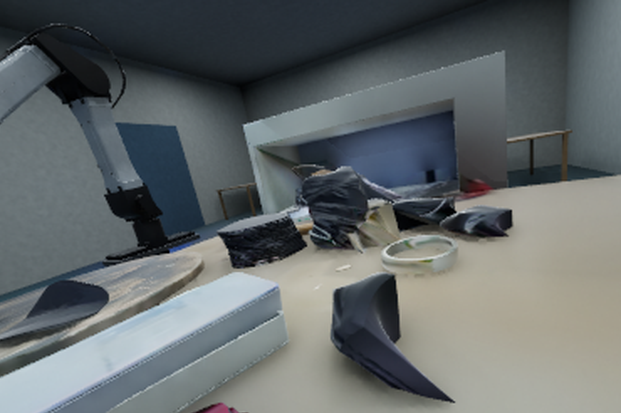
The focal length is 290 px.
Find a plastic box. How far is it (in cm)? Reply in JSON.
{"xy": [175, 363], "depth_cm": 16.7}
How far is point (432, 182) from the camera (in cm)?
99.8
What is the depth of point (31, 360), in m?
0.257
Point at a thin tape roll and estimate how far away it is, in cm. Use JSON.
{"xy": [428, 242], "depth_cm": 36.6}
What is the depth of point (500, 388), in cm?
14.8
